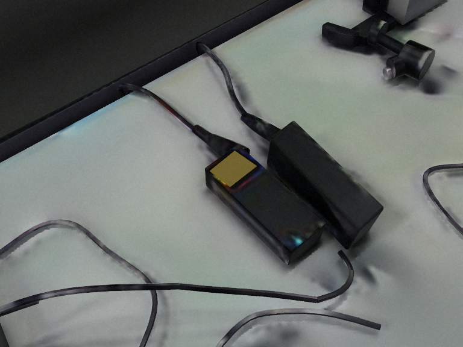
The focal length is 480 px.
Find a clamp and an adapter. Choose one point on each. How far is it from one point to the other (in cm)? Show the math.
Clamp: pixel (415, 60), depth ~ 46.6 cm
Adapter: pixel (331, 182), depth ~ 38.7 cm
Gap in the image plane ~ 15.3 cm
Depth gap = 46.6 - 38.7 = 7.9 cm
Total distance = sqrt(gap in the image plane**2 + depth gap**2) = sqrt(15.3**2 + 7.9**2) = 17.2 cm
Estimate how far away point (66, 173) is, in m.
0.475
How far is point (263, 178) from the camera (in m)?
0.413
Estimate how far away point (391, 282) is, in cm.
38.6
